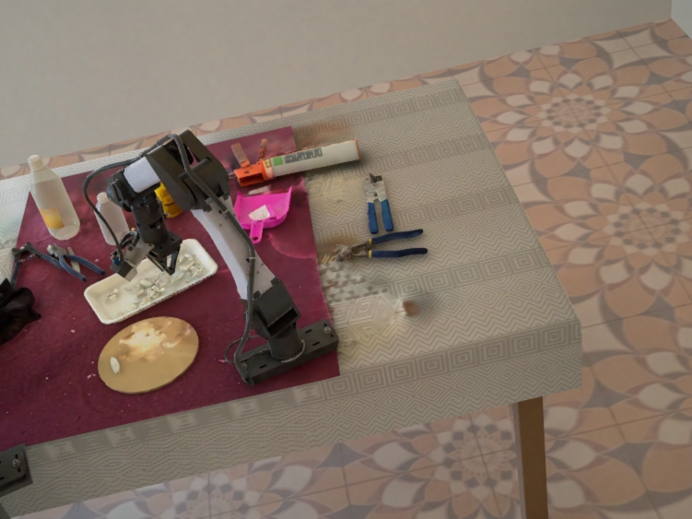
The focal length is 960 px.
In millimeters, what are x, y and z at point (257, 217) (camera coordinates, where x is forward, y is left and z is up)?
(2205, 203, 97)

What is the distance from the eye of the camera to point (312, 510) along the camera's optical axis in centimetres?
255.4

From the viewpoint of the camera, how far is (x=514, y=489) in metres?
2.500

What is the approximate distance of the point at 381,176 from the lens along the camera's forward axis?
2.256m

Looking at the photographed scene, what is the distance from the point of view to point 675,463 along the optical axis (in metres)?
2.482

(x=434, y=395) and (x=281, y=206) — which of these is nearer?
(x=434, y=395)

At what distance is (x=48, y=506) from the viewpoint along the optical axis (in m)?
1.920

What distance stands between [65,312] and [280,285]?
57.6cm

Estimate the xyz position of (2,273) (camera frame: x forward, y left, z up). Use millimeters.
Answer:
(2226, 796, -32)

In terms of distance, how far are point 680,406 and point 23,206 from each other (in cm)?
181.5

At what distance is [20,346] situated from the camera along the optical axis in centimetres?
201.8

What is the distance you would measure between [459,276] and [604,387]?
0.951 meters

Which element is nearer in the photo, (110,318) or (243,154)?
(110,318)

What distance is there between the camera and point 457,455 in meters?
2.611

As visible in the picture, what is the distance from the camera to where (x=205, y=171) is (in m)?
1.689

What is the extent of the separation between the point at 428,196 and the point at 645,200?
1.393 metres

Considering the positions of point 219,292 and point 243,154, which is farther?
point 243,154
